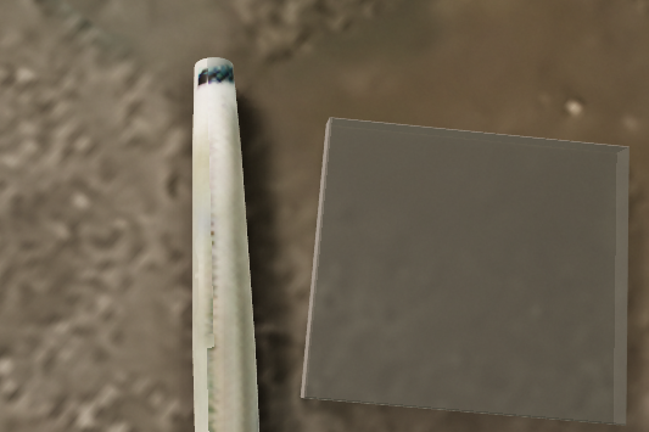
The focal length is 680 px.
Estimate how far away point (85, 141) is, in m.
0.150
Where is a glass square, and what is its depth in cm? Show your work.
Position in the image: (519, 247)
Opposite edges: (314, 257), (628, 285)
Size in pixels = sqrt((628 - 314)^2 + (285 - 257)^2) = 315 px
Actual size ≈ 6.8 cm
Depth = focal length * actual size / size in pixels = 680 * 6.8 / 315 = 14.7 cm
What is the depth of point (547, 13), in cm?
15.9
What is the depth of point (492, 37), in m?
0.158
